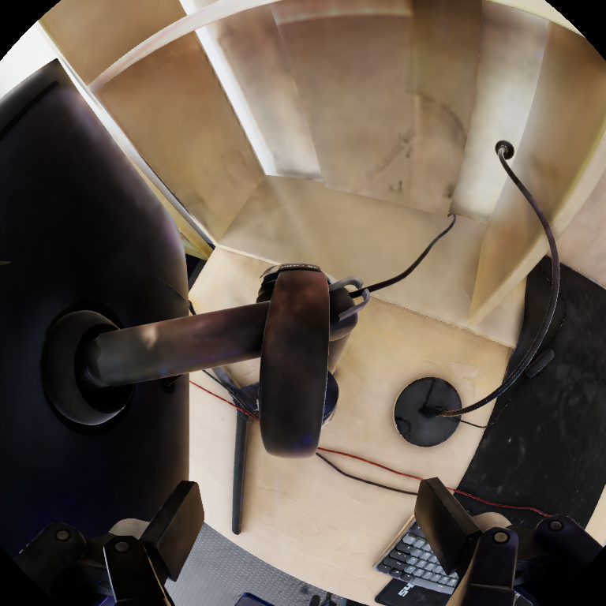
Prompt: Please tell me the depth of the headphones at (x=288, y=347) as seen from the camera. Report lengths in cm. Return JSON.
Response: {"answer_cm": 17.3}

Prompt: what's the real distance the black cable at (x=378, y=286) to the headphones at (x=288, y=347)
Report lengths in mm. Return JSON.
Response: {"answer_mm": 110}

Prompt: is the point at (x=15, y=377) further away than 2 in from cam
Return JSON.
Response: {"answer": true}

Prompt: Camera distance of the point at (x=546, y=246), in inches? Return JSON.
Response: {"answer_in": 7.3}

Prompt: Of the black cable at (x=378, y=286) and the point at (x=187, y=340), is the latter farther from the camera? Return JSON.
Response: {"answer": false}

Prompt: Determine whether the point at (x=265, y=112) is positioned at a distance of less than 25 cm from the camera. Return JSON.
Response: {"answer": false}

